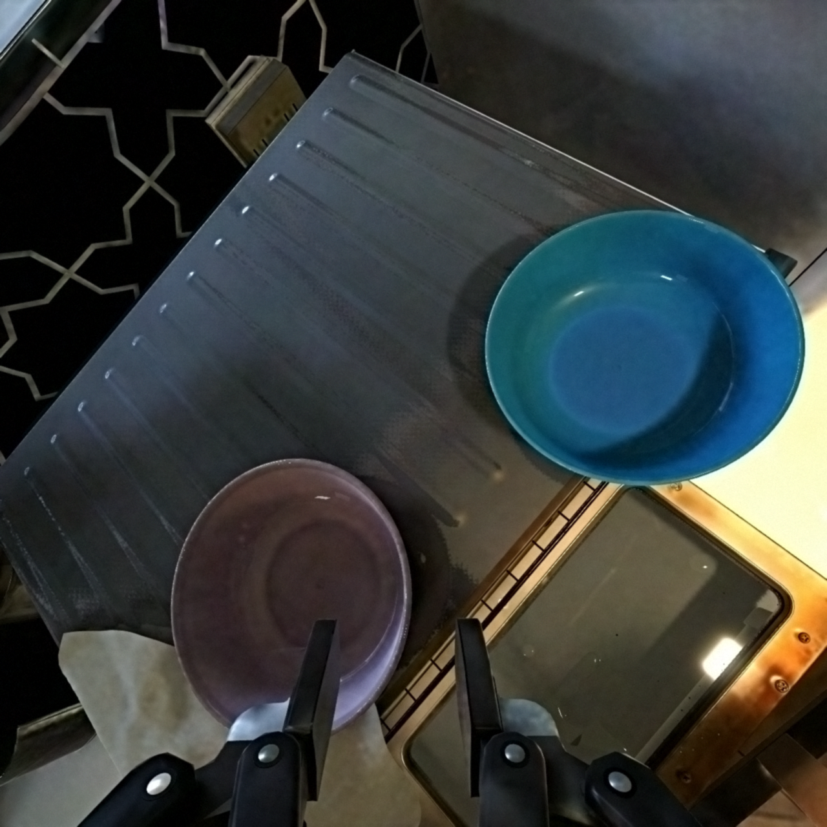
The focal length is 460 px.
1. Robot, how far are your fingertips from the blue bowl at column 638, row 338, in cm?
About 17.3 cm
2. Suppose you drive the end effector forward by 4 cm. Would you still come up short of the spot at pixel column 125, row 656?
Yes
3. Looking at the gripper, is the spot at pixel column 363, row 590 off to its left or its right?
Left
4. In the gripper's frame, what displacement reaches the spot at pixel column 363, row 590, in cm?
2.0 cm left / 3.8 cm down / 8.0 cm forward
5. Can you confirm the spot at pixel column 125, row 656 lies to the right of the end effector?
No
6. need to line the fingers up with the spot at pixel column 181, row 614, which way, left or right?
Left
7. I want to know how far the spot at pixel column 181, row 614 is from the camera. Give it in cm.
About 21.4 cm
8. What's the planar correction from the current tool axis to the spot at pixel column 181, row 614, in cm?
10.3 cm left / 4.1 cm down
